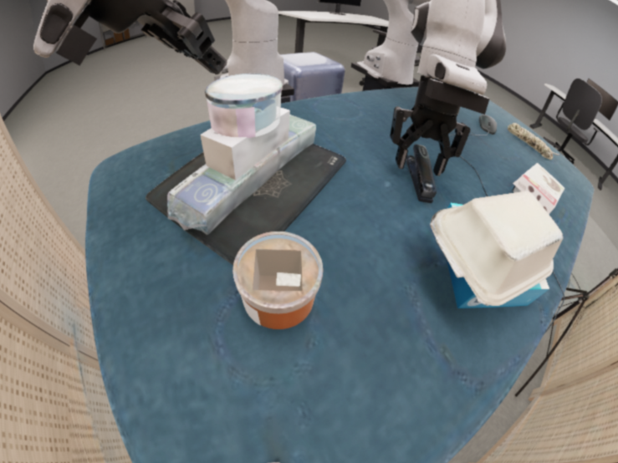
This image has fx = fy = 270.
Length of the straight line joining the white box at (227, 150) and the spot at (195, 30)?
A. 16.2 centimetres
B. 10.3 centimetres
A.
So how far away from us is the beige lidded food container at (518, 228) in this picture?
A. 102.1 centimetres
B. 23.8 centimetres
C. 49.2 centimetres
B.
Depth of the spot at (293, 68) from the viewer?
A. 73.9 centimetres
B. 46.9 centimetres
C. 116.4 centimetres
A.
What's the distance to the white box at (227, 150) from the camera position?
A. 56.4 centimetres
B. 31.9 centimetres
B.
So how far away from us is the black stapler at (426, 187) in this picture?
A. 23.1 centimetres
B. 40.6 centimetres
B.
What distance is the spot at (195, 30) from the camera at?
A. 3.5 centimetres
B. 6.0 centimetres
C. 10.2 centimetres
D. 17.3 centimetres
D.
Depth to the spot at (515, 216), please.
A. 52.7 centimetres
B. 24.9 centimetres
B.
So how far away from us is the spot at (217, 62) in this picture?
A. 25.8 centimetres
B. 12.9 centimetres
A.
